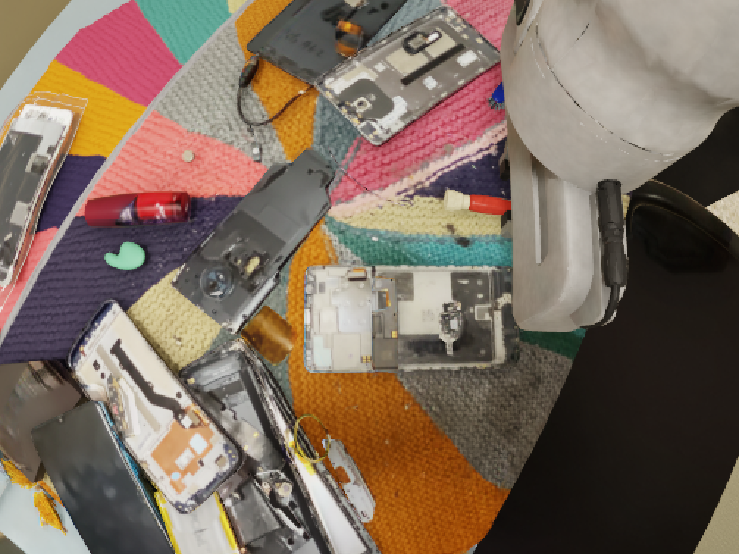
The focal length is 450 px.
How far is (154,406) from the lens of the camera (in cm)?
28.1

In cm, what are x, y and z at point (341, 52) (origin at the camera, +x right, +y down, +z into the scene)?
(-2.1, -18.6, 34.3)

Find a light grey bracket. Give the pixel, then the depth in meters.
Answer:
(351, 478), 0.290 meters

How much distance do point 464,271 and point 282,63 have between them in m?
0.23

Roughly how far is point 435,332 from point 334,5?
12.02 inches

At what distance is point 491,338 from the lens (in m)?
0.31

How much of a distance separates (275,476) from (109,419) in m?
0.13

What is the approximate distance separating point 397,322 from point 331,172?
12.1cm

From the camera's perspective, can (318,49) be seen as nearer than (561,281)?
No

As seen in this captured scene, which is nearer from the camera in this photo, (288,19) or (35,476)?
(35,476)

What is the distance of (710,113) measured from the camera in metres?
0.12

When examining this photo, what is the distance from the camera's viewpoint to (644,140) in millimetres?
140

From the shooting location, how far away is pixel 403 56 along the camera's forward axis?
0.35 m

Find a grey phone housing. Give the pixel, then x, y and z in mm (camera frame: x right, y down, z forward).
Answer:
[368,91], at (0, -149, 346)

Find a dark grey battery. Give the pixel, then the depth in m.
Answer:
(246, 512), 0.270 m

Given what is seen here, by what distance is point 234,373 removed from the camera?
0.29 meters

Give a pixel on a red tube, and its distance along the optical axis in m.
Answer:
[162, 213], 0.300 m

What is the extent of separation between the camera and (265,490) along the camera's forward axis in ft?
0.90

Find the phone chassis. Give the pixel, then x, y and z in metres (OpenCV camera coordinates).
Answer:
(487, 310), at (0.084, 0.024, 0.317)

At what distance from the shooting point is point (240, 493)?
0.895 ft

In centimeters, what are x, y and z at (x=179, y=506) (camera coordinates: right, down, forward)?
(-13.0, 15.7, 26.4)

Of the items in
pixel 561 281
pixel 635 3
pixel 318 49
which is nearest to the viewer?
pixel 635 3
